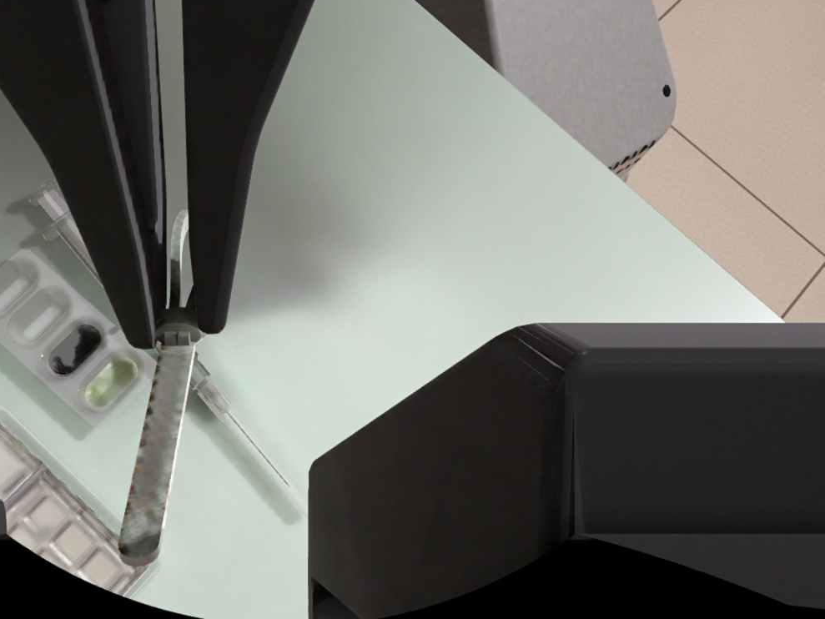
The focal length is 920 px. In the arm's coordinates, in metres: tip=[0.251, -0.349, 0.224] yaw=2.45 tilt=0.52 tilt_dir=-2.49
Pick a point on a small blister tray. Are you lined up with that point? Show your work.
Small blister tray: at (7, 310)
Where the gripper would land: (162, 615)
Offset right in the image ≈ -0.058 m
Offset up in the image ≈ 0.099 m
Image right, in the arm's axes = (cos(yaw), sin(yaw)) = (cos(2.45), sin(2.45)) = (-0.770, 0.638)
Image up, in the arm's axes = (-sin(yaw), cos(yaw)) = (-0.638, -0.770)
Move = offset right × image right + offset up × image up = -0.058 × (-0.770, 0.638) + 0.099 × (-0.638, -0.770) = (-0.019, -0.113) m
New position = tip + move = (0.251, -0.349) + (-0.019, -0.113) = (0.232, -0.462) m
Length of the move = √((-0.019)² + (-0.113)²) = 0.115 m
Lined up (within 0.02 m)? 0.115 ≥ 0.02, so no
